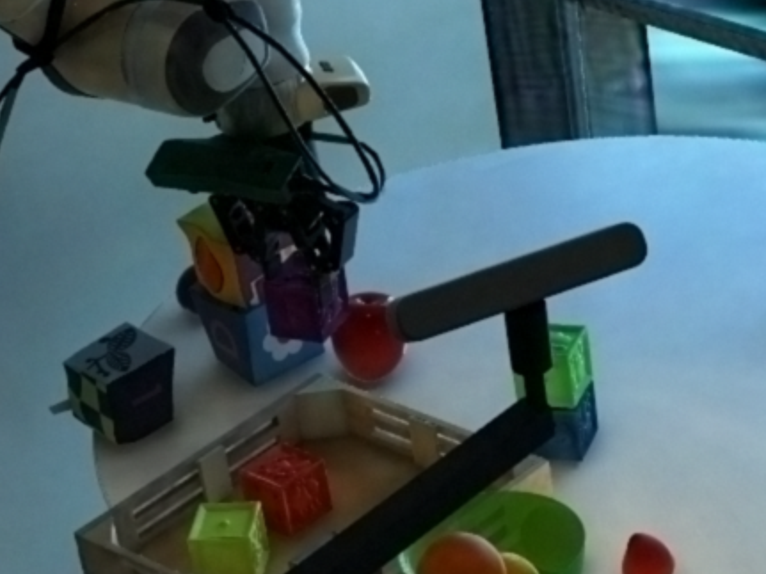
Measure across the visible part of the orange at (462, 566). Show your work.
Actual span ≈ 7.0 cm
Edges: (415, 566), (504, 566)
Span in the image = 504 − 415 = 89 px
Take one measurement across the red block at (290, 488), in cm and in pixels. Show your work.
Actual span ≈ 7.4 cm
Edges: (265, 452), (313, 522)
Span in the image = √((313 − 265)² + (522 − 452)²) = 85 px
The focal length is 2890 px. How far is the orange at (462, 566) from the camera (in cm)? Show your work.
Depth = focal length × actual span / span in the image = 2890 × 7.0 / 89 = 227.3 cm
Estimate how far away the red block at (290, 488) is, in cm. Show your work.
Depth = focal length × actual span / span in the image = 2890 × 7.4 / 85 = 251.6 cm
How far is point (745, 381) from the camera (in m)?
2.660
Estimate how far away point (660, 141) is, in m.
3.075
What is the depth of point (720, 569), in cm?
241.8
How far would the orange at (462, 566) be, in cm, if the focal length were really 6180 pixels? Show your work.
Depth = focal length × actual span / span in the image = 6180 × 7.0 / 89 = 486.1 cm
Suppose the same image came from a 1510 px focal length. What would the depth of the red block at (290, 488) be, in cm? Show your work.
Depth = focal length × actual span / span in the image = 1510 × 7.4 / 85 = 131.5 cm
